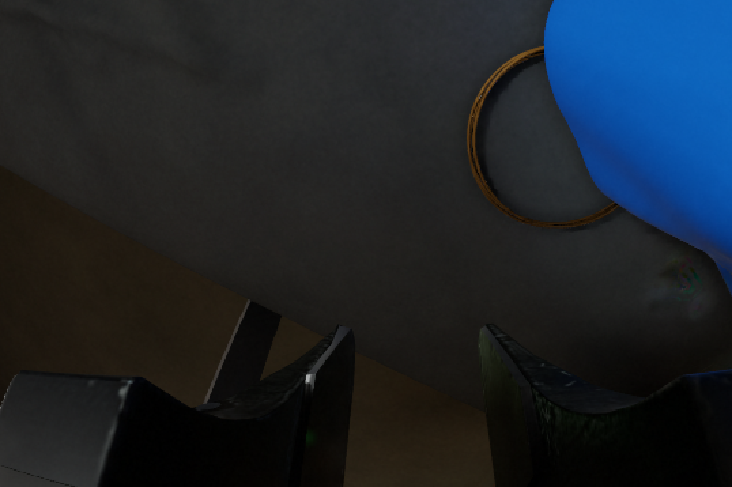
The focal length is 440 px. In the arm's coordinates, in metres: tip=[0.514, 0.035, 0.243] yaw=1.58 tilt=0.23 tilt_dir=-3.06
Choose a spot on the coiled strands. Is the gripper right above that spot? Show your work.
Coiled strands: pixel (474, 121)
Spot straight below the gripper: (414, 163)
Error right in the picture ≈ 0.035 m
Error up in the picture ≈ 0.028 m
Picture right, in the arm's axes = (cos(yaw), sin(yaw)) = (cos(1.58), sin(1.58)) = (-0.009, 1.000)
Picture up, in the arm's axes = (-sin(yaw), cos(yaw)) = (-1.000, -0.009)
Move = error right * picture right + error up * picture up = 0.035 * (-0.009, 1.000) + 0.028 * (-1.000, -0.009) = (-0.028, 0.035) m
New position = tip + move = (0.514, 0.035) + (-0.028, 0.035) = (0.486, 0.070) m
Distance to move = sqrt((-0.028)^2 + 0.035^2) = 0.045 m
Lined up (within 0.02 m)? 0.045 >= 0.02, so no
